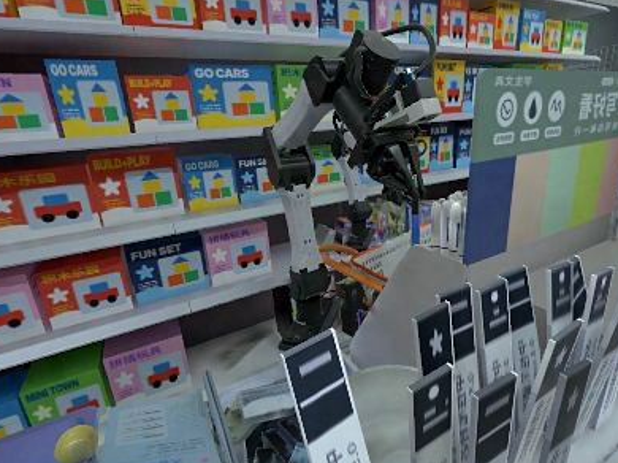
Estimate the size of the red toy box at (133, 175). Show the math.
Physical size ≈ 27.8 cm
Edges: (129, 149), (142, 221)
Size in the image = √((142 − 129)² + (221 − 149)²) = 73 px
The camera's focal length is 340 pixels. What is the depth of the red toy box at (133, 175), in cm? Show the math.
Distance = focal length × physical size ÷ size in the image = 340 × 27.8 ÷ 73 = 129.5 cm
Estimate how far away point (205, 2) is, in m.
1.246
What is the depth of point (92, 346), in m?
1.488
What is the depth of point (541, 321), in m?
0.330
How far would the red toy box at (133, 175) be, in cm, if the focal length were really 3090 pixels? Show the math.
Distance = focal length × physical size ÷ size in the image = 3090 × 27.8 ÷ 73 = 1176.7 cm
